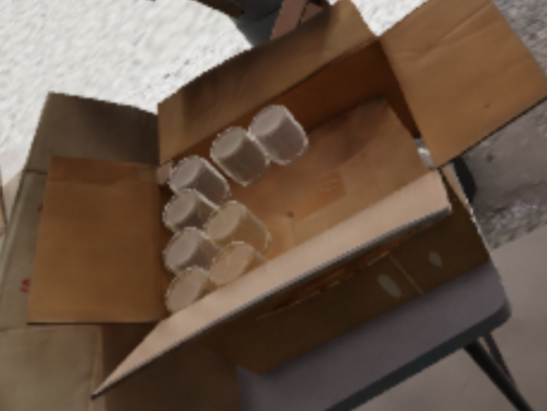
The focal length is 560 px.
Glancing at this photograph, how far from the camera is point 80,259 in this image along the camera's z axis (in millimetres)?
686

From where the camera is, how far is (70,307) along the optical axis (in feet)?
2.10

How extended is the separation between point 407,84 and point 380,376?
0.36 m

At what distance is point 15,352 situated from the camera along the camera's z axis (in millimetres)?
709

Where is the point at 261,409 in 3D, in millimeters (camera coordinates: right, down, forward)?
(-12, 276, 764)

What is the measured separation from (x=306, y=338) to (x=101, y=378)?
25.2 centimetres

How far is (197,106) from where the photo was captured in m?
0.85

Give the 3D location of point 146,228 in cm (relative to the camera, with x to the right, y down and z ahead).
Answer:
(-15.4, 2.9, 74.0)

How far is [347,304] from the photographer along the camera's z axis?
697 mm

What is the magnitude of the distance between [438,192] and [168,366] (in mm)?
457

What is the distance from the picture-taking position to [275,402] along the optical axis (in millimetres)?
757

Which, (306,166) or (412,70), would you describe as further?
(306,166)

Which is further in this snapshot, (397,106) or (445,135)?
(397,106)

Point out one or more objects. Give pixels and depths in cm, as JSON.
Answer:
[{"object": "open brown cardboard box", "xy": [108, 259], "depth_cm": 69.4}, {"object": "jar", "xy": [249, 166], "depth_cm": 77.5}]

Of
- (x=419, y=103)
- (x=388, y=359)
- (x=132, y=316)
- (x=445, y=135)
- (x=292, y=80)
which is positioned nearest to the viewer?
(x=445, y=135)

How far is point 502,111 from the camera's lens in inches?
20.42

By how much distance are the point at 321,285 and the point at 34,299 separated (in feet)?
1.00

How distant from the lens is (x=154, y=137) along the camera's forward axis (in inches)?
39.69
